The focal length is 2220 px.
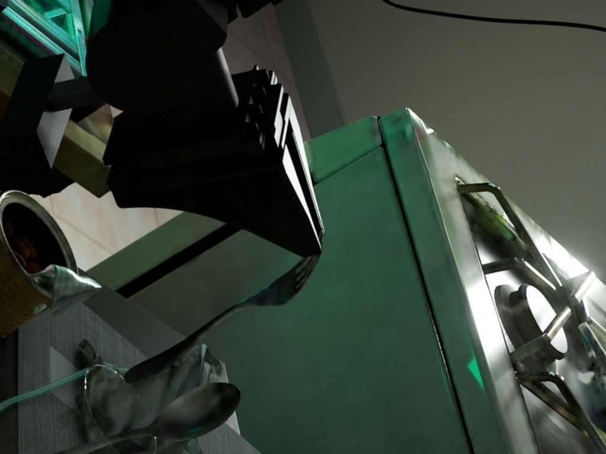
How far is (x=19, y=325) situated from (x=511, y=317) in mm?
635

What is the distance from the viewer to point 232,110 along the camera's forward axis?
1.234 m

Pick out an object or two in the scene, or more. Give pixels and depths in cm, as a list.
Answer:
- fork [276, 290]: 132.2 cm
- steel spoon [186, 417]: 141.3 cm

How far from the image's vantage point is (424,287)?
6.284ft

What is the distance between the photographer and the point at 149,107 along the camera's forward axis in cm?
114.2

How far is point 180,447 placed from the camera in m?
1.572

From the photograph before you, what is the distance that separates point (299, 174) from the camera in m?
1.278

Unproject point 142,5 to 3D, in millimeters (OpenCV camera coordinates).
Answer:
(-81, -112, 1126)

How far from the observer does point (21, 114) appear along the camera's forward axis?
1.234 meters

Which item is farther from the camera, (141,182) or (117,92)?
(141,182)

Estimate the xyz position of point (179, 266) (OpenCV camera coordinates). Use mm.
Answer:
(-117, 37, 2099)

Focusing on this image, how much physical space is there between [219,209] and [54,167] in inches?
24.32

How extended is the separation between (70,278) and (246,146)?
309 mm

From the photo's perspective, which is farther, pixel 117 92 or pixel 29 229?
pixel 29 229

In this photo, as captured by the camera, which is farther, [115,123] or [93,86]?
[115,123]

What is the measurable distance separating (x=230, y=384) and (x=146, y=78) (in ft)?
1.065

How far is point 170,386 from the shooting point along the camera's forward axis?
1579 millimetres

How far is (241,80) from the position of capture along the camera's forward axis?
1.266m
